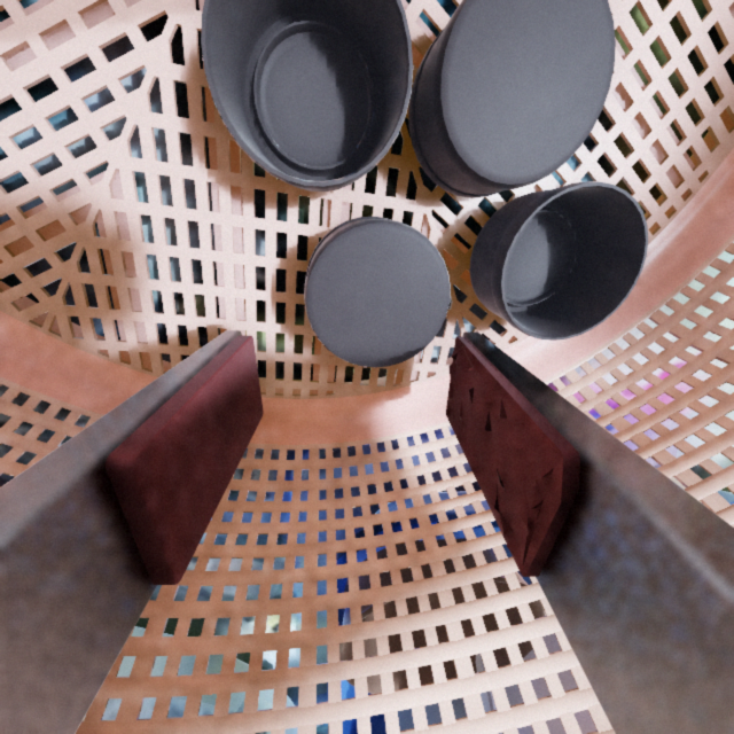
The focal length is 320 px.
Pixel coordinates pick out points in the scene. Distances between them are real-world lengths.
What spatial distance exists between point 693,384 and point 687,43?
0.259ft

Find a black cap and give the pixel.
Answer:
(389, 264)

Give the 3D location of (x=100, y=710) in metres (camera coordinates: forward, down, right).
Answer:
(0.057, 0.062, -0.048)

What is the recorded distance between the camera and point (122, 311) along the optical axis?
82 millimetres

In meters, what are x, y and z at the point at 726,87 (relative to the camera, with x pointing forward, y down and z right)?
(0.076, -0.067, 0.086)

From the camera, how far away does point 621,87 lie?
0.07 m

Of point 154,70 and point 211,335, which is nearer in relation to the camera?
point 154,70

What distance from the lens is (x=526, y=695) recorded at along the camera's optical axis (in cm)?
6.3

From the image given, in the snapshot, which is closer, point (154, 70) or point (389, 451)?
point (154, 70)

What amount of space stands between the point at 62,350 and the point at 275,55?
3.44 inches

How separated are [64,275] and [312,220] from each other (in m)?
0.06

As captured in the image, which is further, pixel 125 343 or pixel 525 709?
pixel 125 343

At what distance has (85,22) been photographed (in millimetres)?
61

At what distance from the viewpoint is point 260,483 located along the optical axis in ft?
0.30

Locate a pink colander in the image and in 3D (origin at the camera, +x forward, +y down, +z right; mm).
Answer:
[31,348], at (82, -5, -87)

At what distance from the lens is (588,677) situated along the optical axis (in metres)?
0.03

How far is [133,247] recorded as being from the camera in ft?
0.25

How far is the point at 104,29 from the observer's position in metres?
0.06

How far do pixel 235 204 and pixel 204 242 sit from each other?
1.2 centimetres
